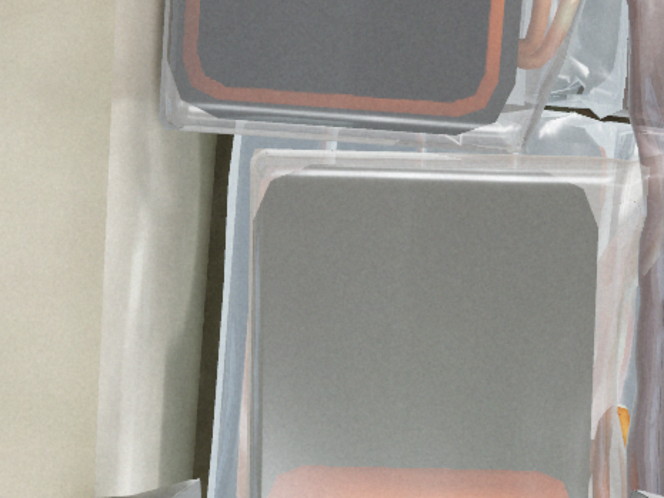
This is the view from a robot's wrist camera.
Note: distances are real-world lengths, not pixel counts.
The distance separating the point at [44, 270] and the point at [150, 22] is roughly 53mm.
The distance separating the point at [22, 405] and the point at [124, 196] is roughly 40mm.
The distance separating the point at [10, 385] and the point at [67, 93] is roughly 48mm.
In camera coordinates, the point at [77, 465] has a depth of 217mm.
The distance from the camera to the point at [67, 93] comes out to 207mm.
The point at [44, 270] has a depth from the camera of 211mm.
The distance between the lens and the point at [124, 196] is 225mm.
